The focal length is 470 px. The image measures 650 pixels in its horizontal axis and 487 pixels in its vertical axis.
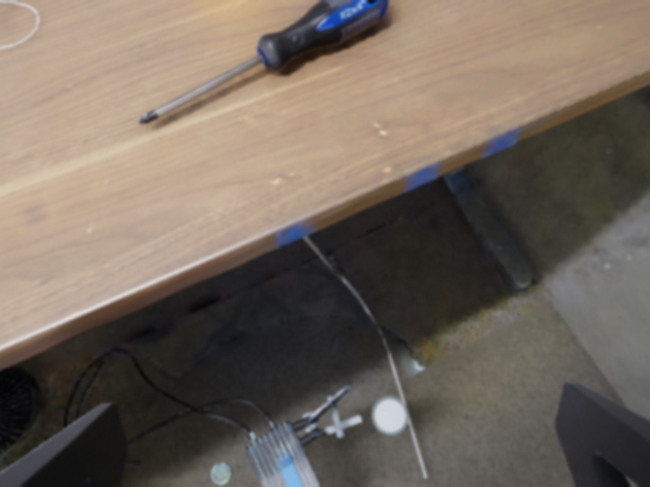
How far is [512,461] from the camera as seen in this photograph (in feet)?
3.359

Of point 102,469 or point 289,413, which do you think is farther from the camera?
point 289,413

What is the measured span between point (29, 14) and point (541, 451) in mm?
1161

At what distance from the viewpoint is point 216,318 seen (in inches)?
46.86

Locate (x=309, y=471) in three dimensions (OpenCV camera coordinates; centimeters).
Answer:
(-2.2, 33.5, 69.4)

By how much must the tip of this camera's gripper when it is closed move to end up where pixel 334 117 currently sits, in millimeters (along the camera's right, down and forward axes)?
(3, -131, 240)

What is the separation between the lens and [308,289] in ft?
3.987

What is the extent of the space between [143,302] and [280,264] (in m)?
0.942

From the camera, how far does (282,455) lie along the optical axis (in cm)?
70.4

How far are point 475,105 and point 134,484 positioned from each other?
1068mm

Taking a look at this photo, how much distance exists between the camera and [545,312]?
1166mm

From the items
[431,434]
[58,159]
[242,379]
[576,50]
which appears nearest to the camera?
[58,159]

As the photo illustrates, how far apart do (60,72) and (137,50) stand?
6.2 centimetres

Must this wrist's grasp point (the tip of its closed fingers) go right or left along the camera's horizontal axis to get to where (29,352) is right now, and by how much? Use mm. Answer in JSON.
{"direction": "left", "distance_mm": 187}

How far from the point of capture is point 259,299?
1209 millimetres

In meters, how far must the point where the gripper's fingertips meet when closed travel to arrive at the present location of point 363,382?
1.046

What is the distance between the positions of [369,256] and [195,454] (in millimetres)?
626

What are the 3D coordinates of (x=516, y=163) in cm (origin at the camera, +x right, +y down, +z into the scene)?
(44.5, -18.5, 108.2)

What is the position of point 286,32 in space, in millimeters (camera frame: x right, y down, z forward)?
(-28, -156, 350)

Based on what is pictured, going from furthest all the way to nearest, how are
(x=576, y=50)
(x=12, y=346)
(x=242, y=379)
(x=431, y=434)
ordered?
(x=242, y=379) → (x=431, y=434) → (x=576, y=50) → (x=12, y=346)

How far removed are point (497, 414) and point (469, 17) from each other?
36.71 inches

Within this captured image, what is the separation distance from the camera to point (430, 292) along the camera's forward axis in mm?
1200

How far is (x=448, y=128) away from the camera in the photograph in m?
0.339

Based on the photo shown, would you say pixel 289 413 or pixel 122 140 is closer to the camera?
pixel 122 140

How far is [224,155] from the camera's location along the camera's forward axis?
0.335 metres

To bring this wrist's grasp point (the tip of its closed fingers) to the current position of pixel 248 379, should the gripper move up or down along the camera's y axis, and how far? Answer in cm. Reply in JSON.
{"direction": "down", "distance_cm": 28.5}

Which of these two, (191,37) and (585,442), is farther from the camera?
(191,37)
